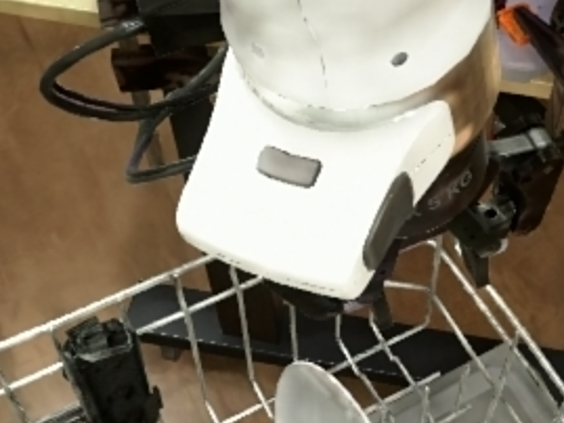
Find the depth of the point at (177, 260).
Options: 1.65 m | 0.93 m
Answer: 1.65 m
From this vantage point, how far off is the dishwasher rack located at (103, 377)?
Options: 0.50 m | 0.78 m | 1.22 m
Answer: 0.78 m
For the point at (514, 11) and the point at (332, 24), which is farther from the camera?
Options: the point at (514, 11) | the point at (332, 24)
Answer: the point at (514, 11)
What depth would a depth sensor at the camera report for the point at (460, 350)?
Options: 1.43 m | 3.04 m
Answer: 1.43 m
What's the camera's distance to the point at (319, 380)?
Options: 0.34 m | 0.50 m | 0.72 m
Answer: 0.72 m
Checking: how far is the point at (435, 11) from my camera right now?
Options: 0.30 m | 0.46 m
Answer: 0.30 m
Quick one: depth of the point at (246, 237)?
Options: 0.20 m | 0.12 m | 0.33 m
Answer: 0.33 m
